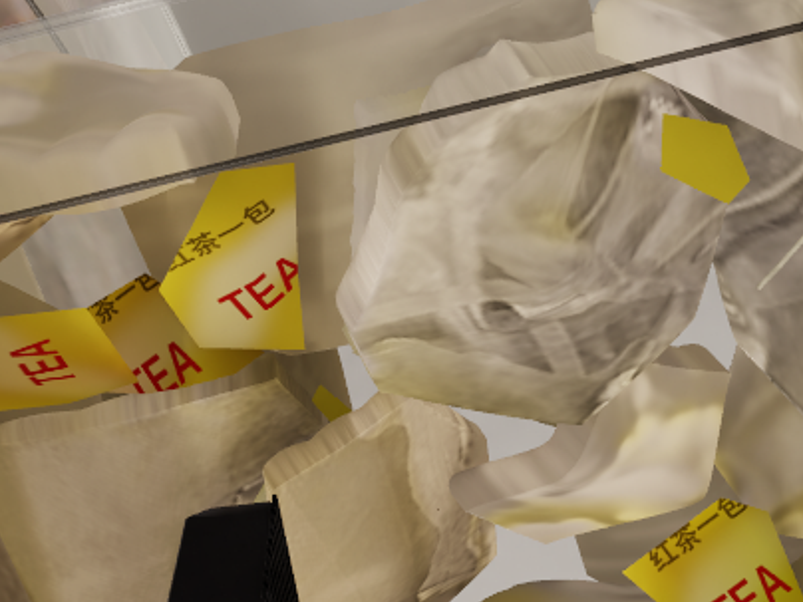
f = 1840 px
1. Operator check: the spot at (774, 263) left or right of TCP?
right
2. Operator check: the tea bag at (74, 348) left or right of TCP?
left
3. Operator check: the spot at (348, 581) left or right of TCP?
left
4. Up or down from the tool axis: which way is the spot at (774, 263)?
down
